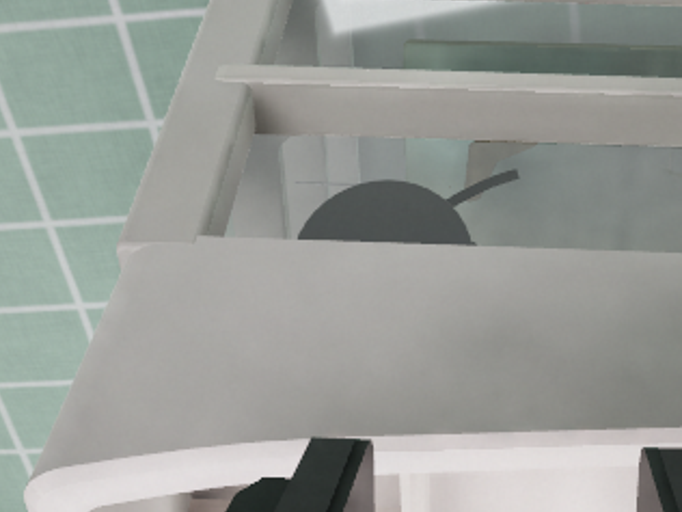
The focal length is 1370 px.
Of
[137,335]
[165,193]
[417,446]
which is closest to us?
[417,446]

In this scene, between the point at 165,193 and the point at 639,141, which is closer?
the point at 165,193

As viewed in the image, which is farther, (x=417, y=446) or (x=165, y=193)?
(x=165, y=193)

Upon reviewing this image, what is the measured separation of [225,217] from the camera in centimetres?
27.4

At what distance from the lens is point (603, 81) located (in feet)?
0.950

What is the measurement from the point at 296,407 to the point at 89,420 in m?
0.033

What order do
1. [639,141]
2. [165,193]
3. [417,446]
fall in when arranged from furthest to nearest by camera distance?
[639,141] > [165,193] > [417,446]

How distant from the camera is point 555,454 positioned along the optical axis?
21.3 cm

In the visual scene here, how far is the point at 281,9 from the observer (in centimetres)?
33.1

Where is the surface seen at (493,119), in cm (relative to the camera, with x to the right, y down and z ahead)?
(3.3, -2.9, 29.4)

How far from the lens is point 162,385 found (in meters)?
0.225

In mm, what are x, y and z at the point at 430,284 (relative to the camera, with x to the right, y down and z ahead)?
(16, 5, 242)

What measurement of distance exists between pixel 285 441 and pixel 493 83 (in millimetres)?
109

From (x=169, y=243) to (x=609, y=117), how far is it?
9.9 centimetres

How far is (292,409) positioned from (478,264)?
0.047 m

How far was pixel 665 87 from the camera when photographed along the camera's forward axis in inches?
11.28

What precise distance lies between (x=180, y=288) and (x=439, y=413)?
0.181 feet

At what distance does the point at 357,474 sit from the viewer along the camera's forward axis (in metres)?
0.143

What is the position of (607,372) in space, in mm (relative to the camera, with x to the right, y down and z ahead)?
(44, 19, 221)

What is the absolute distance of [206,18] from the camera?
31.8 centimetres

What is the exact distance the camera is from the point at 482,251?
248 mm

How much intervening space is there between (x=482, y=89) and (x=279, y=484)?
156 millimetres
